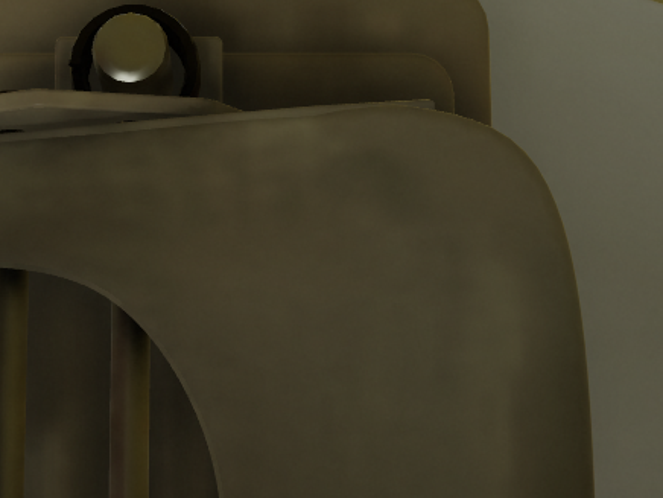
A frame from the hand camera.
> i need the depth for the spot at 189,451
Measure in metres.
approximately 0.127 metres
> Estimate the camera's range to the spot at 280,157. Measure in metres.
approximately 0.107 metres
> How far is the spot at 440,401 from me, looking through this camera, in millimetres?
approximately 100 millimetres
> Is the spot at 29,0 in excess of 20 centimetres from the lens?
no
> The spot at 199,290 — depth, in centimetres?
approximately 10.6 centimetres
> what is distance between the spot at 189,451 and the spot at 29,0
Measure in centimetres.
approximately 4.6 centimetres
